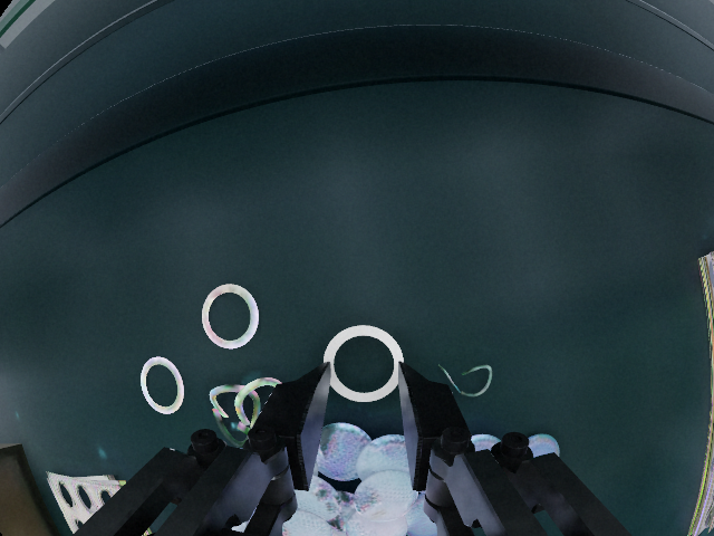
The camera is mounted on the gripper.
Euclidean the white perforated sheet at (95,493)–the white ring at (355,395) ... 21.7 centimeters
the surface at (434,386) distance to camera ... 8.8 centimeters
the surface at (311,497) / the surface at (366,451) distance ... 3.7 centimeters
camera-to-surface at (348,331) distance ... 12.4 centimeters
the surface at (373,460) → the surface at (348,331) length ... 6.4 centimeters
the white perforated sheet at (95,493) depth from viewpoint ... 12.4 centimeters
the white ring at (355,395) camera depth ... 12.3 centimeters
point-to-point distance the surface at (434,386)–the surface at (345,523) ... 10.3 centimeters
